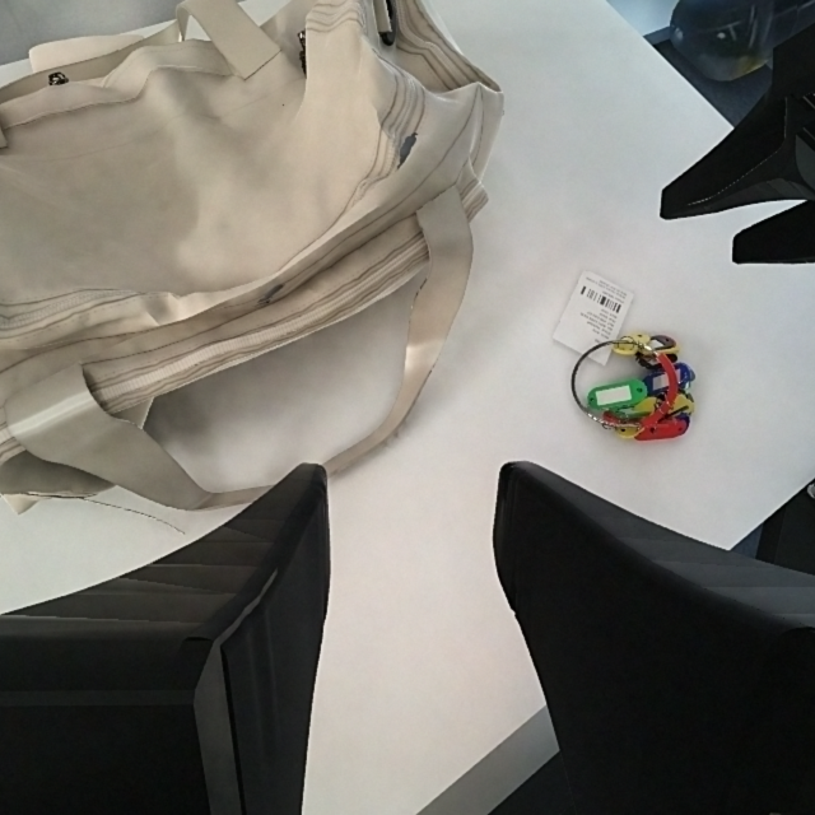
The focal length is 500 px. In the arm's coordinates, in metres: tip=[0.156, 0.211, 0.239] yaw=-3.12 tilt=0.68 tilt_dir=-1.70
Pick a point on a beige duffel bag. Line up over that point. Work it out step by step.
Beige duffel bag: at (121, 237)
Going straight down, the gripper lands at: (338, 564)
Gap right in the image ≈ -0.143 m
Gap up in the image ≈ 0.183 m
Image right, in the arm's axes = (cos(yaw), sin(yaw)) = (cos(-3.12), sin(-3.12)) = (-1.000, -0.022)
Image up, in the arm's axes = (-sin(yaw), cos(yaw)) = (0.022, -1.000)
Move = gap right * image right + gap up * image up = -0.143 * (-1.000, -0.022) + 0.183 * (0.022, -1.000) = (0.147, -0.180) m
New position = tip + move = (0.156, 0.211) + (0.147, -0.180) = (0.303, 0.031) m
Distance to move = sqrt(0.147^2 + (-0.180)^2) = 0.232 m
Lined up to begin with (within 0.02 m)? 0.232 >= 0.02, so no
